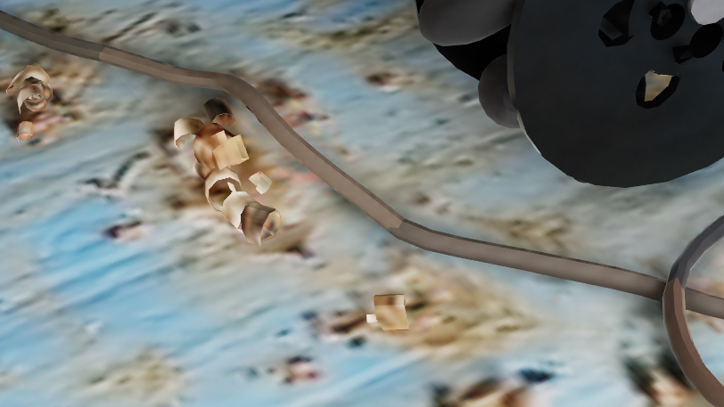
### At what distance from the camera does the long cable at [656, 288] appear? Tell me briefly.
The long cable at [656, 288] sits about 0.563 m away.

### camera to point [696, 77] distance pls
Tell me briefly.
Point [696, 77] sits about 0.569 m away.

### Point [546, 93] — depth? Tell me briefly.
Estimated at 0.539 m.

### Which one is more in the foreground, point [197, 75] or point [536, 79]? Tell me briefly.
Closer: point [536, 79]

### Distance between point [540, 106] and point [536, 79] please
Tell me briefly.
0.011 m

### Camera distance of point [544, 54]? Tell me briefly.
0.529 m, roughly.

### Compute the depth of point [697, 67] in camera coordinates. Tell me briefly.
Close to 0.566 m.

